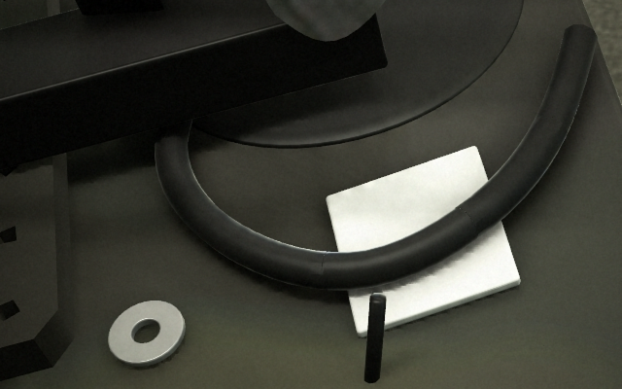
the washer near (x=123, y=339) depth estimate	0.36 m
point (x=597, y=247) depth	0.35 m
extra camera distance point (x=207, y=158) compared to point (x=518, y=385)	0.07 m
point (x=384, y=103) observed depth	0.40 m
